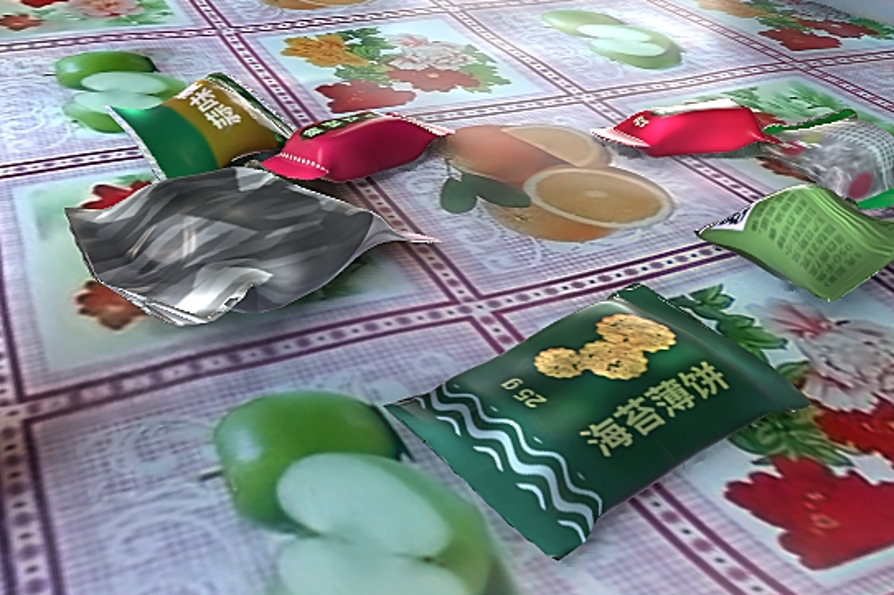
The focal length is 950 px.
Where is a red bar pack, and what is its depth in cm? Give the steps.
Position in the image: (721, 132)
Edge pixels: (608, 141), (760, 120)
Apparent size = sqrt((760 - 608)**2 + (141 - 120)**2) = 153 px
True size ~ 5.8 cm
Depth = focal length * true size / apparent size = 950 * 5.8 / 153 = 36.0 cm
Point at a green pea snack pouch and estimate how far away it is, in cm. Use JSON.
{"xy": [225, 107], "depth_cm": 33.5}
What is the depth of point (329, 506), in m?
0.199
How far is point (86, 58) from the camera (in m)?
0.423
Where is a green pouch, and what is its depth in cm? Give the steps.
Position in the image: (789, 238)
Edge pixels: (776, 276), (821, 186)
Apparent size = sqrt((821 - 776)**2 + (276 - 186)**2) = 101 px
True size ~ 3.1 cm
Depth = focal length * true size / apparent size = 950 * 3.1 / 101 = 29.2 cm
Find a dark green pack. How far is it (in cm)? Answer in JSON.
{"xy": [531, 432], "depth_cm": 20.9}
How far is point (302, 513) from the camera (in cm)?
19.7
